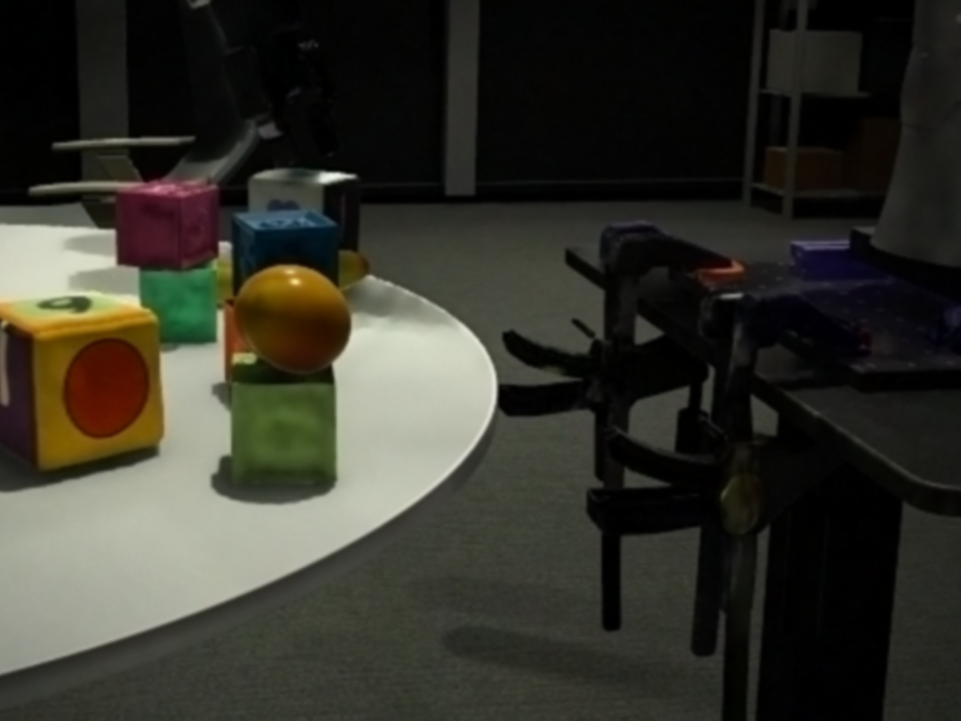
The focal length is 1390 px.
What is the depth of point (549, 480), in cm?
280.7
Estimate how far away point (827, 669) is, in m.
0.983
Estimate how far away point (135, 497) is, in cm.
69.7
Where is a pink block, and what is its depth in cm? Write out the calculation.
Position in the image: (165, 228)
Edge pixels: (115, 227), (218, 227)
Span in the image = 218 - 115 = 103 px
Physical span ≈ 7.4 cm
Depth = focal length · physical span / span in the image = 1390 · 7.4 / 103 = 99.9 cm
